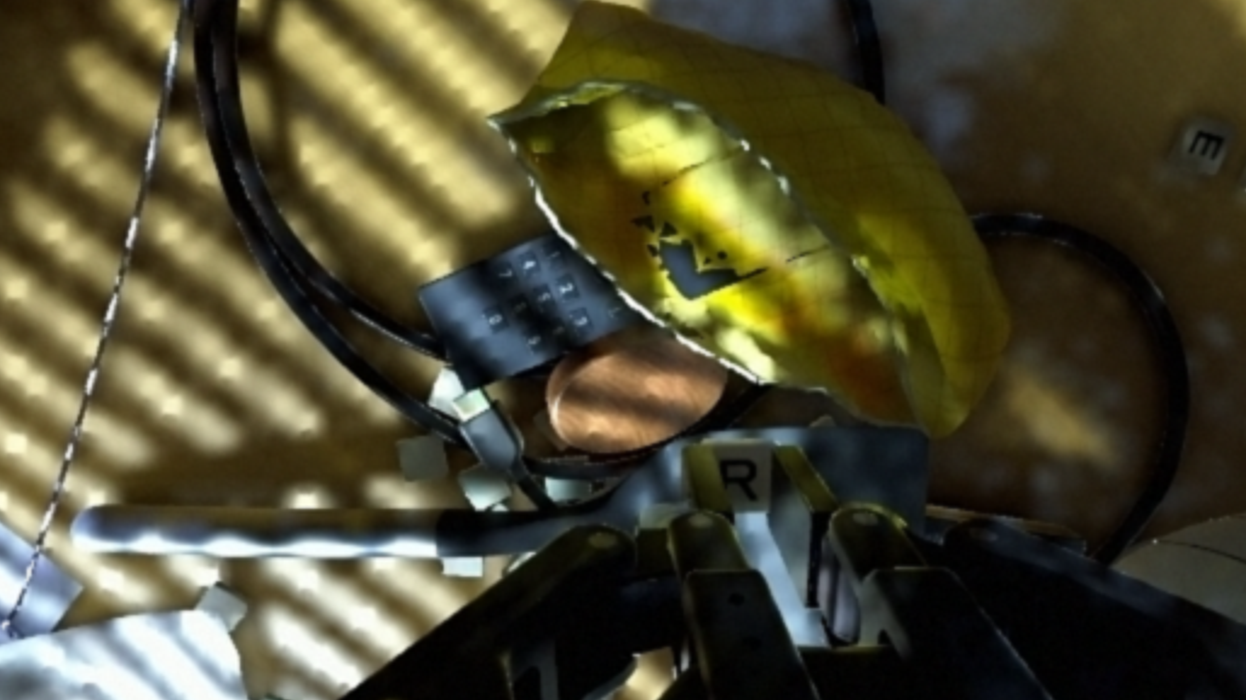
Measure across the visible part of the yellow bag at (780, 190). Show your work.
True span: about 10.3 cm
Edge pixels: (677, 336), (855, 87)
Span in the image = sqrt((855 - 677)^2 + (336 - 87)^2) = 306 px
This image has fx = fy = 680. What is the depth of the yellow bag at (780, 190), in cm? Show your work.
Depth = focal length * true span / span in the image = 680 * 10.3 / 306 = 22.9 cm
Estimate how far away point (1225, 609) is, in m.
0.216
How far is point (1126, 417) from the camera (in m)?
0.295
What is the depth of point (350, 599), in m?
0.314
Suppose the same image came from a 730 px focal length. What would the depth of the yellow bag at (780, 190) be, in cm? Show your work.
Depth = focal length * true span / span in the image = 730 * 10.3 / 306 = 24.6 cm
